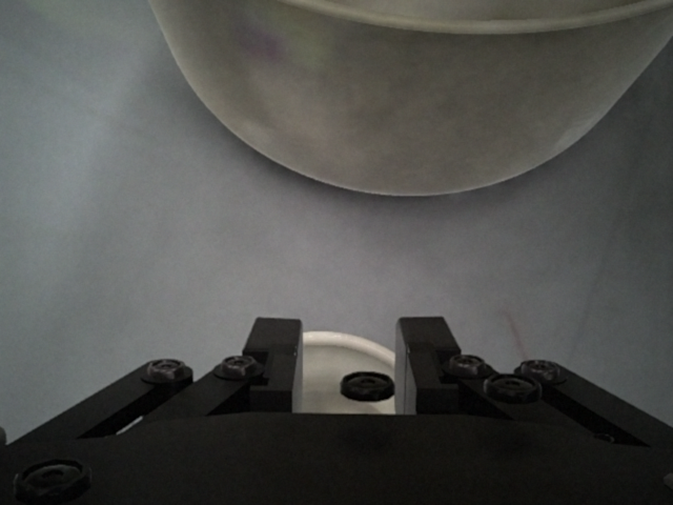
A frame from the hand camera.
Is point (389, 404) further back in the scene than point (199, 498)? True or false?
true
Judging from the image, how far is point (319, 457) from point (562, 390)? Give it in cm. Roughly is fine.
4 centimeters
How far away from the viewer does point (516, 497) sit? Give it in cm. Roughly is fine.
7 centimeters
